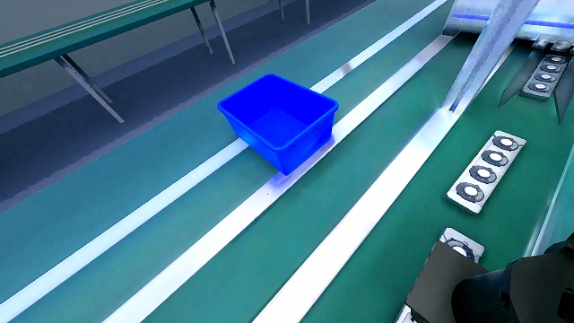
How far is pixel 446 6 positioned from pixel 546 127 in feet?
2.55

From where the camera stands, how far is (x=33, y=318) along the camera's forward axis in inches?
12.50

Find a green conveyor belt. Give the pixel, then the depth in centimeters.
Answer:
(395, 123), 46.8 centimeters

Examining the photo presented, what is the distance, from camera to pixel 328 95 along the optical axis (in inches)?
22.70

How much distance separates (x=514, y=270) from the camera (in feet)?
0.35

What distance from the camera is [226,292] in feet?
0.99

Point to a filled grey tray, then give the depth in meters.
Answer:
(530,94), 0.448 meters

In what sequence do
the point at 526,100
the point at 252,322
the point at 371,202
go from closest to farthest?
the point at 252,322 → the point at 371,202 → the point at 526,100

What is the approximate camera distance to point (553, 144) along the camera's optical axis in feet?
1.23

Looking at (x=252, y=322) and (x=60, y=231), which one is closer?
(x=252, y=322)

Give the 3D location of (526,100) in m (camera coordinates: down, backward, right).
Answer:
(-0.143, -0.453, 0.557)

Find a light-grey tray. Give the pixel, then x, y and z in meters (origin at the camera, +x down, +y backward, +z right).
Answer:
(469,242), at (0.118, -0.283, 0.265)

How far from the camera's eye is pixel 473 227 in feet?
1.00

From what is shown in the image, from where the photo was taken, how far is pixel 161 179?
46.4cm

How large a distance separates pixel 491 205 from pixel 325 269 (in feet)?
0.97

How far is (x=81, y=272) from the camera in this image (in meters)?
0.35

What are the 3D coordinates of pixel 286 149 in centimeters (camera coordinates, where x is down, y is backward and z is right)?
(-2.1, -33.5, -0.1)

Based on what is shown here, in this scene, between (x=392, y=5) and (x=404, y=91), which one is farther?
(x=392, y=5)

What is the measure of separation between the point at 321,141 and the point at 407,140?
0.625 ft

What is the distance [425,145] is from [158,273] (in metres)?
0.56
